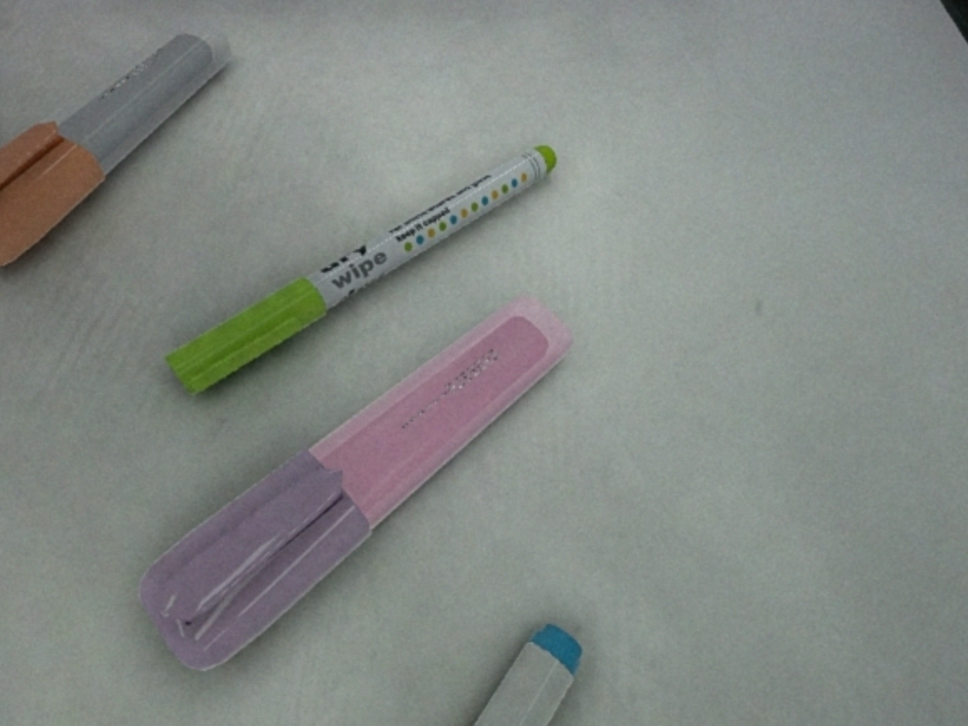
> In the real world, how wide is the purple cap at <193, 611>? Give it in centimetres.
2.6 cm
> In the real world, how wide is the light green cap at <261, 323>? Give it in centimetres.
1.3 cm
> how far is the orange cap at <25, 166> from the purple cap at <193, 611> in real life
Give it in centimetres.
14.0 cm
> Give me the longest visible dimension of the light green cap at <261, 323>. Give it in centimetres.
4.2 cm
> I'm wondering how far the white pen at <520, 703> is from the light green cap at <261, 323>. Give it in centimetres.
10.9 cm
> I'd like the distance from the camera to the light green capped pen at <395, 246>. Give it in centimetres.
16.8 cm
